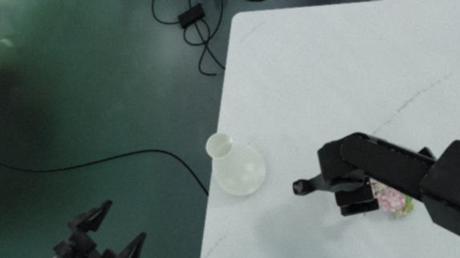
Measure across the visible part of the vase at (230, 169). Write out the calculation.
Physical size ≈ 10.9 cm
Opposite edges: (221, 187), (244, 143)
Size in the image = √((244 - 221)² + (187 - 143)²) = 50 px
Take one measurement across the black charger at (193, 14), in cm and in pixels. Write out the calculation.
Physical size ≈ 12.8 cm
Opposite edges: (179, 23), (202, 9)
Size in the image = √((202 - 179)² + (23 - 9)²) = 27 px
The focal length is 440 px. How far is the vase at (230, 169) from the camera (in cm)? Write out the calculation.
Depth = focal length × physical size / size in the image = 440 × 10.9 / 50 = 95.9 cm
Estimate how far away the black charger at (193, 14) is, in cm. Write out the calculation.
Depth = focal length × physical size / size in the image = 440 × 12.8 / 27 = 208.6 cm
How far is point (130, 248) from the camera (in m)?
0.79
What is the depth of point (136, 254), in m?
0.82
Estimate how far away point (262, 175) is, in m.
0.95
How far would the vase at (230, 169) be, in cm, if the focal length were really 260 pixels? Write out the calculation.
Depth = focal length × physical size / size in the image = 260 × 10.9 / 50 = 56.7 cm
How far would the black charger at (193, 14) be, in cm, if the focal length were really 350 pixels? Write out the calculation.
Depth = focal length × physical size / size in the image = 350 × 12.8 / 27 = 165.9 cm
